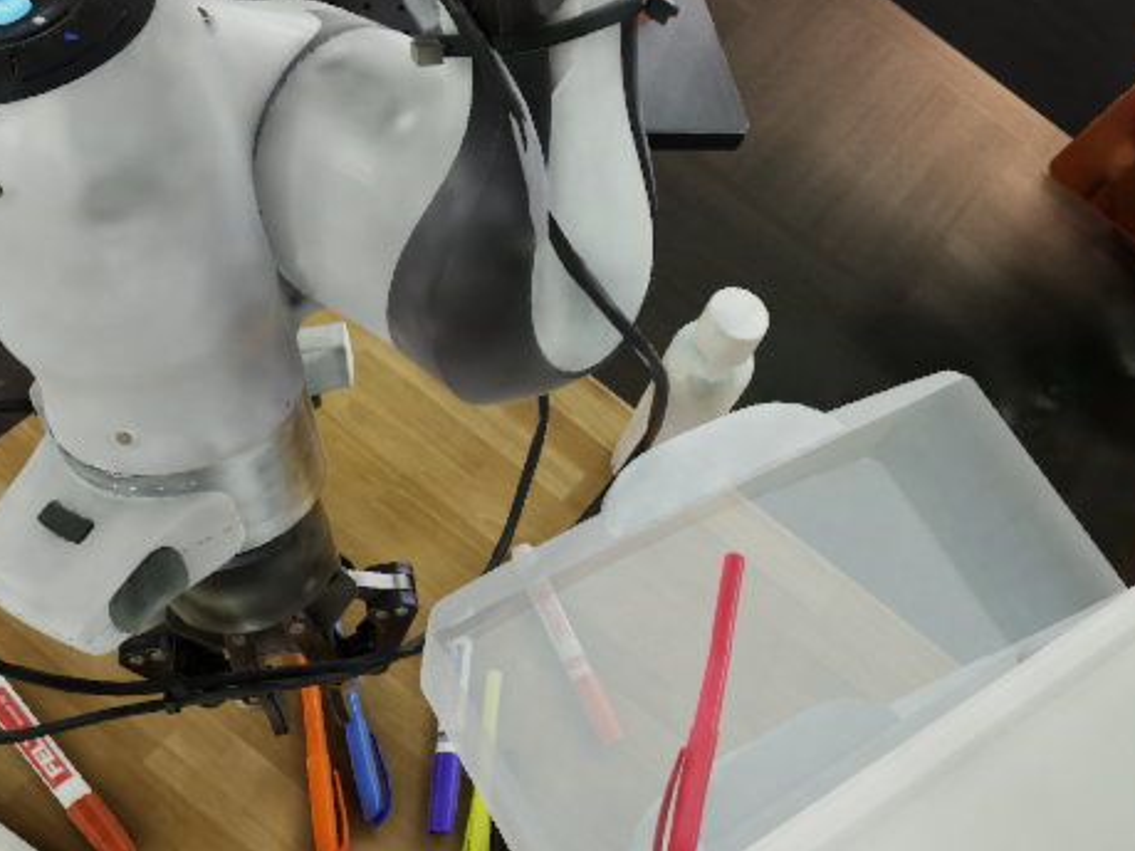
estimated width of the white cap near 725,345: 3.2 centimeters.
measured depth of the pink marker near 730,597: 40.0 centimeters.
